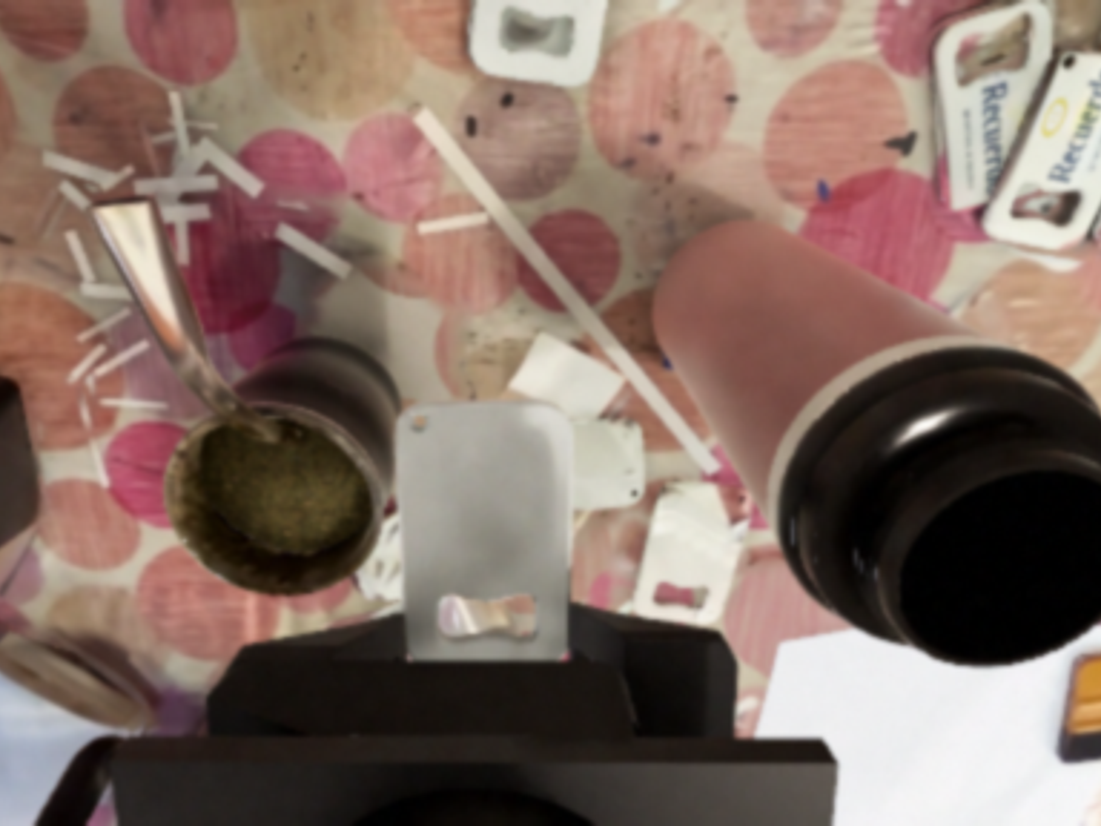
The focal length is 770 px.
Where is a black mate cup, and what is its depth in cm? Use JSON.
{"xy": [288, 385], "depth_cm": 28.1}
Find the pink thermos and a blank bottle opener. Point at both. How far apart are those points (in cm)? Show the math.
Pink thermos: at (809, 357), depth ≈ 19.7 cm
Blank bottle opener: at (474, 514), depth ≈ 20.0 cm
Offset in the image plane ≈ 9.5 cm
Depth offset = 20.0 − 19.7 = 0.3 cm
Straight-line distance = √(offset in the image plane² + depth offset²) = √(9.5² + 0.3²) = 9.5 cm
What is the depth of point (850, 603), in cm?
18.1
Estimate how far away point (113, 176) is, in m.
0.32
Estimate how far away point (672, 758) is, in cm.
10.8
